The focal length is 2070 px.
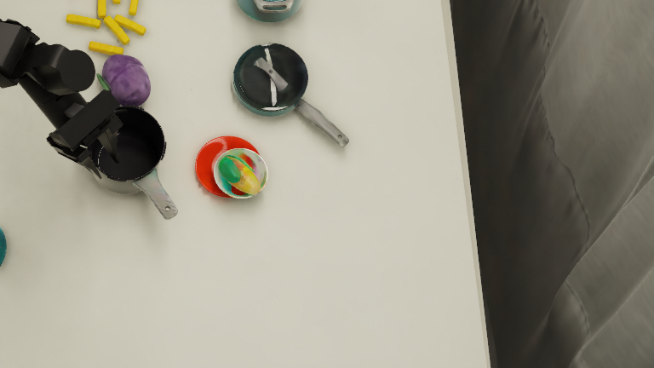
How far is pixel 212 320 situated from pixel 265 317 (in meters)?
0.077

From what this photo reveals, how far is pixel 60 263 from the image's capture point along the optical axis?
300.6 cm

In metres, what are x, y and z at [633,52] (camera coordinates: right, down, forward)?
(0.420, -0.180, 2.828)

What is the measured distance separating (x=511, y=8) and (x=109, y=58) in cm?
81.0

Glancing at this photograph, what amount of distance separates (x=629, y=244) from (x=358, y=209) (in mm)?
430

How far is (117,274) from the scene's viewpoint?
9.872 feet

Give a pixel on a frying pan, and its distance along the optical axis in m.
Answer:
(319, 119), 3.104 m

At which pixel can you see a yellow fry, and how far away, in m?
(124, 36), 3.140 m

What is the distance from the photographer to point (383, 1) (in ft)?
10.576

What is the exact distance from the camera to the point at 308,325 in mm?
3011

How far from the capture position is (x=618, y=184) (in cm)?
304.5

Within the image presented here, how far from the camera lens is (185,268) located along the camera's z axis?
302.3 cm

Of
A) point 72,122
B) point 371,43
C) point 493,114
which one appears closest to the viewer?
point 72,122

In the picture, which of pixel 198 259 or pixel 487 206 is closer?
pixel 198 259

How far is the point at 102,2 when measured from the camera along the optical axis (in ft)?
10.363

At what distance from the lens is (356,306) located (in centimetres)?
303.0

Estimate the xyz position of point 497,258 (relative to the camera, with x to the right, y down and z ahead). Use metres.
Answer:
(0.310, 0.135, 3.749)

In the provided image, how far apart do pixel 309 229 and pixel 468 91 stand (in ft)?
3.193

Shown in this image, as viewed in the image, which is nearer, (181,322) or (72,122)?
(72,122)
